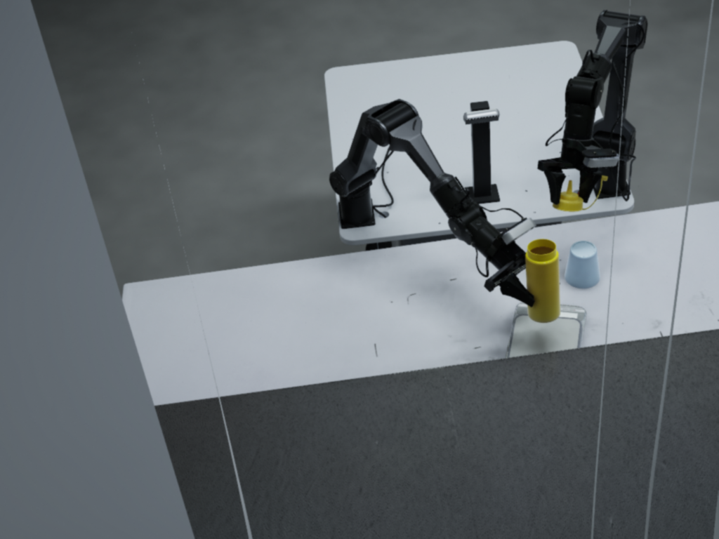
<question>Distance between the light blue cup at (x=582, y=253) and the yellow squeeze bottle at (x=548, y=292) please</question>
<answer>0.27 metres</answer>
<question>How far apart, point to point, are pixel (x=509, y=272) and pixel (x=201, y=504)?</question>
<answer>0.75 metres</answer>
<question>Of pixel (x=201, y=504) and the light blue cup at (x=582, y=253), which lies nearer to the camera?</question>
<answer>pixel (x=201, y=504)</answer>
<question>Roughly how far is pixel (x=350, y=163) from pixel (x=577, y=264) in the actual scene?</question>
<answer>0.55 metres</answer>
